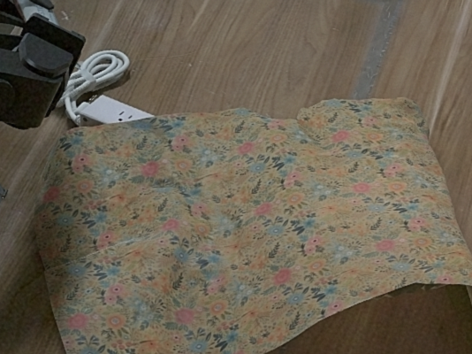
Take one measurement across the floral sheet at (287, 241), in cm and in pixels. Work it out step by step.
True size ≈ 47.6 cm
Opposite edges: (42, 261), (459, 228)
Size in the image = √((459 − 42)² + (261 − 228)²) = 418 px
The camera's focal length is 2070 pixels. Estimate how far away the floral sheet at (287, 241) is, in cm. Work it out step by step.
Depth = focal length × true size ÷ size in the image = 2070 × 47.6 ÷ 418 = 235.7 cm
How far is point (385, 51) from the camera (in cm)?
276.0
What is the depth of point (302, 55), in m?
2.734
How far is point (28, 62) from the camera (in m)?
2.174
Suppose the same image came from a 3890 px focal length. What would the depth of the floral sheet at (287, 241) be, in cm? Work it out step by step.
Depth = focal length × true size ÷ size in the image = 3890 × 47.6 ÷ 418 = 443.0 cm
